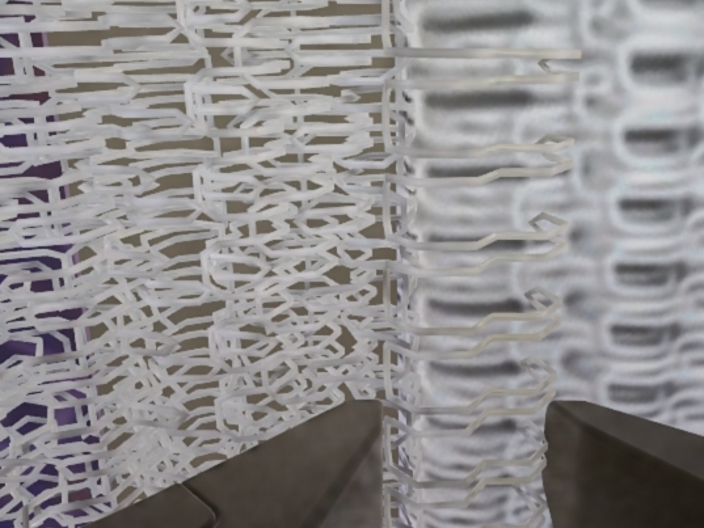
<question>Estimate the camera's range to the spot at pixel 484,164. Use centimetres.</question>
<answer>8.4</answer>
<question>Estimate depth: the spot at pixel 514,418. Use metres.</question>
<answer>0.095</answer>
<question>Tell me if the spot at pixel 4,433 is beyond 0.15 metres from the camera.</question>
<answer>no</answer>
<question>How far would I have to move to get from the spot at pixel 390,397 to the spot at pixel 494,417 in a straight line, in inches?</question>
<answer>1.0</answer>
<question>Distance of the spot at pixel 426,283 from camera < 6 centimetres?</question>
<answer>no</answer>
